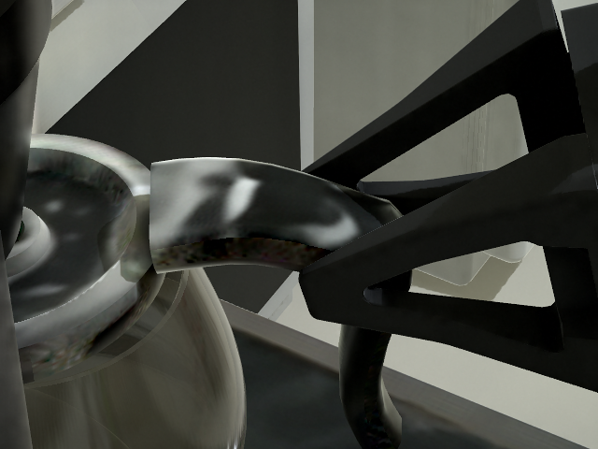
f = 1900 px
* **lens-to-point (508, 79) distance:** 47cm.
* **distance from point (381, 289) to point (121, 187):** 8cm.
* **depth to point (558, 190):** 42cm.
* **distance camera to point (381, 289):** 46cm.
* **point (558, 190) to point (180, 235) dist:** 10cm.
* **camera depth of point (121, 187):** 49cm.
